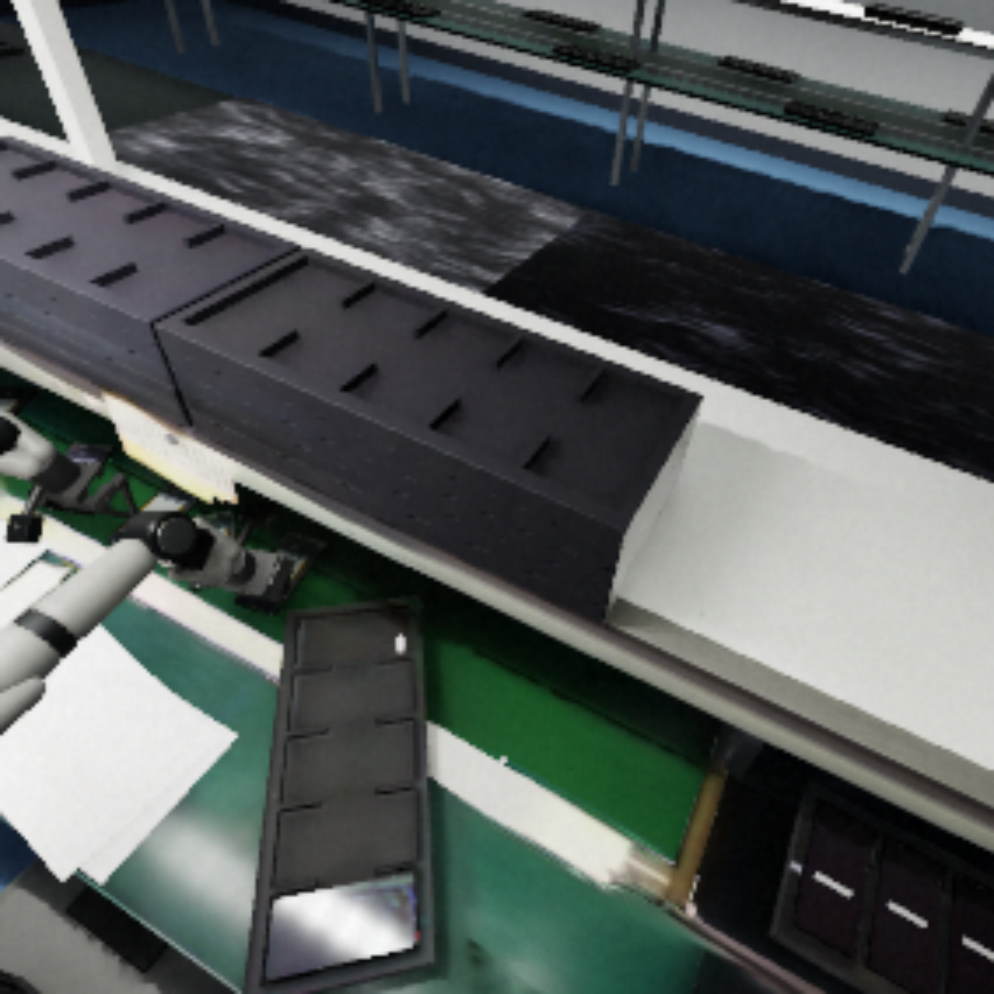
width of the black tray at pixel (369, 652) in scene (cm): 20.5
distance between the shiny silver panel at pixel (362, 911) and the black tray at pixel (369, 652) (cm): 34.0
the black tray at pixel (369, 652) tip-to-tip length (cm): 49.4
